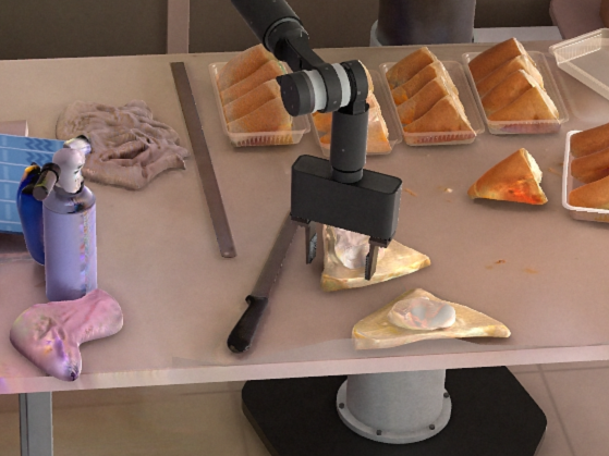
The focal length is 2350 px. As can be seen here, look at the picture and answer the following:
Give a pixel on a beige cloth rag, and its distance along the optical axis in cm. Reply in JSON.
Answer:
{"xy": [123, 135], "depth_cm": 340.3}

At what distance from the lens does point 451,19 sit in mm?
3801

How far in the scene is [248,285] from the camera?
124.84 inches

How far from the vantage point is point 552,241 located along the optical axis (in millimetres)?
3291

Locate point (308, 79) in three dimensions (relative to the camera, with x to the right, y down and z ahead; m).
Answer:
(0.006, -0.188, 2.980)

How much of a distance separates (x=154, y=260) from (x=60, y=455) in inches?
44.67

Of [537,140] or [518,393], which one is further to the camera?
[518,393]

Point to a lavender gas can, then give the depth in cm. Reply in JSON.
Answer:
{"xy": [76, 256], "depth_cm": 306.3}

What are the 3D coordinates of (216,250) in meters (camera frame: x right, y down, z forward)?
(-0.122, 0.032, 3.235)

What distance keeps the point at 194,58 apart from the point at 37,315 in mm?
757

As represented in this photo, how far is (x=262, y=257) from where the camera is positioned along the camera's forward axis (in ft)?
10.588

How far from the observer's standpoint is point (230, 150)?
3449 mm

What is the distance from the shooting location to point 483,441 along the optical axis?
427.6 cm

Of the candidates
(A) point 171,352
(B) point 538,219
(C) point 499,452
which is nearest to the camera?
(A) point 171,352

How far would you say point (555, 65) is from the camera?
3.696 m

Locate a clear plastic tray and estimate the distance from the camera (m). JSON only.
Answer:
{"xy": [589, 62], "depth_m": 3.706}

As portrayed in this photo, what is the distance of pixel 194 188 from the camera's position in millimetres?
3361

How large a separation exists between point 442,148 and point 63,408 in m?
1.193

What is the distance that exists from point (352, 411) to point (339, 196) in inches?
49.36

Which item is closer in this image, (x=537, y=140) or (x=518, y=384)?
(x=537, y=140)

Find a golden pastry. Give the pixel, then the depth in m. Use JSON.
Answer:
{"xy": [512, 185], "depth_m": 3.335}
